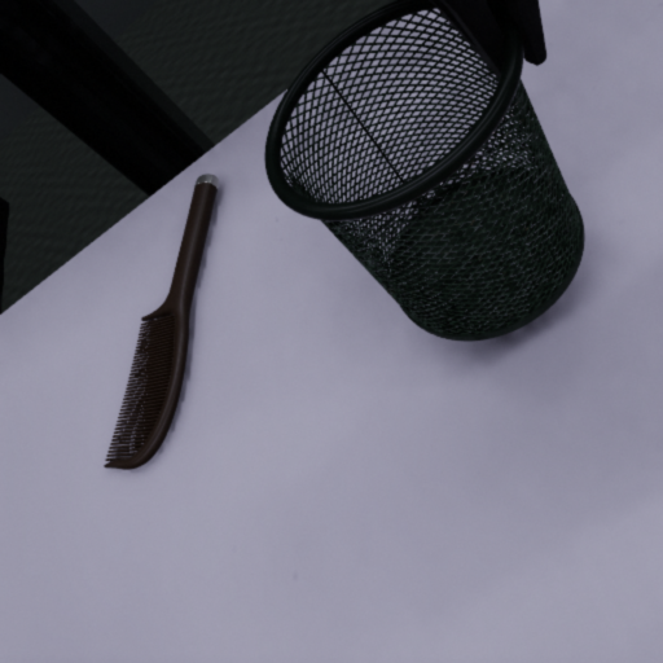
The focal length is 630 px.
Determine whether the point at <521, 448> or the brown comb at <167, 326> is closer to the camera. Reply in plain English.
It's the point at <521, 448>.
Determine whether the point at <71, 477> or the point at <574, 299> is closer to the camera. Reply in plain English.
It's the point at <574, 299>.
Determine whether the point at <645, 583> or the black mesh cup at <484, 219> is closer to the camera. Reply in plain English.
It's the point at <645, 583>.
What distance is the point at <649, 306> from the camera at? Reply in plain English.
About 0.266 metres.
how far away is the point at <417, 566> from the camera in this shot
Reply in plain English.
Depth: 0.266 metres.
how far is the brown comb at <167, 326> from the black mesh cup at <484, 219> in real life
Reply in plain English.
roughly 0.226 metres
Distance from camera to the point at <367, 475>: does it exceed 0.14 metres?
yes
